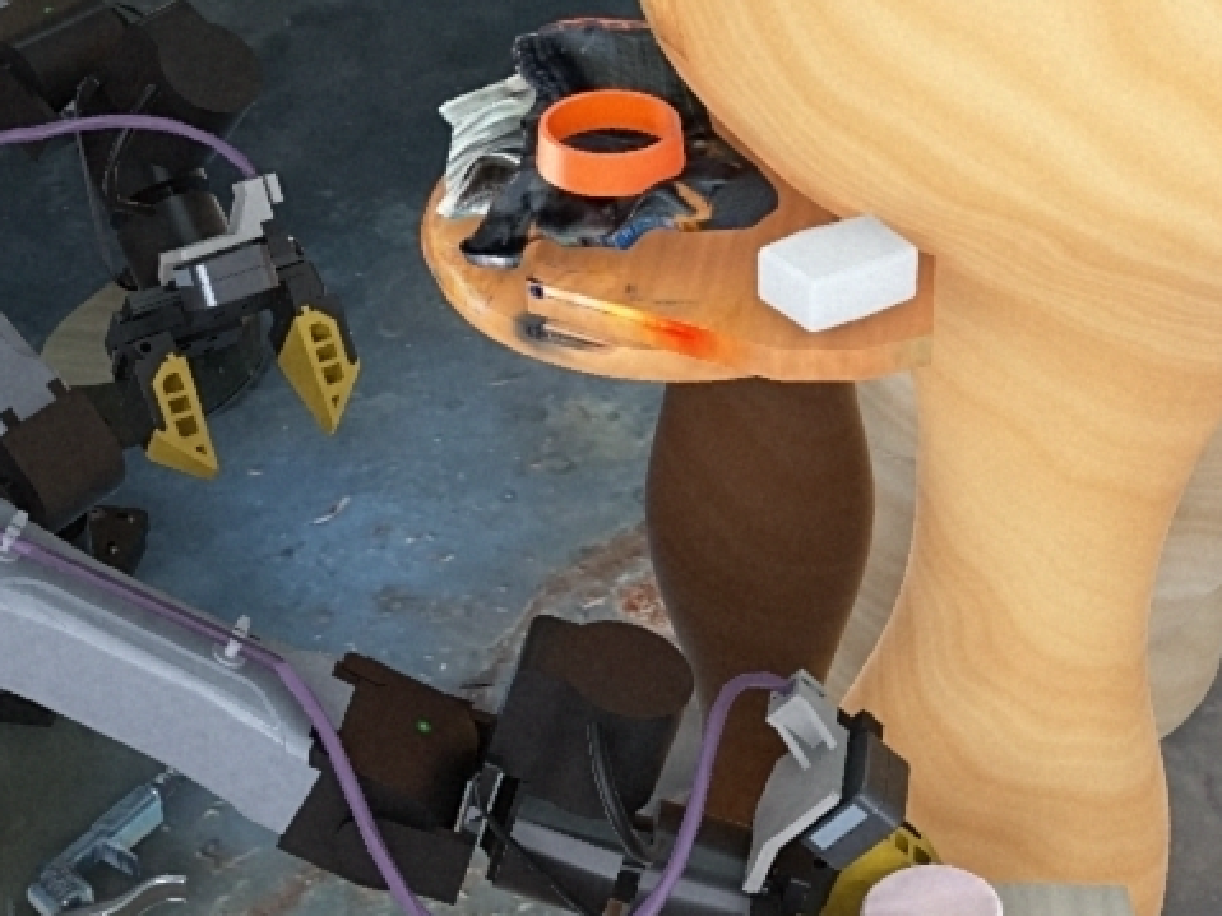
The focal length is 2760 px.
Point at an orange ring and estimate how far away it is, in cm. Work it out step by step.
Position in the image: (626, 177)
Edges: (538, 142), (683, 142)
Span in pixels = 683 - 538 = 145 px
True span ≈ 6.5 cm
Distance from the camera = focal length · true span / span in pixels = 2760 · 6.5 / 145 = 123.7 cm
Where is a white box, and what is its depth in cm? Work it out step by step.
Position in the image: (886, 266)
Edges: (759, 295), (915, 249)
Span in pixels = √((915 - 759)² + (295 - 249)²) = 163 px
True span ≈ 7.0 cm
Distance from the camera = focal length · true span / span in pixels = 2760 · 7.0 / 163 = 118.5 cm
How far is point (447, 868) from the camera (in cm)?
112.8
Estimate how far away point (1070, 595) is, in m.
1.408
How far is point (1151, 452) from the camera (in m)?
1.361
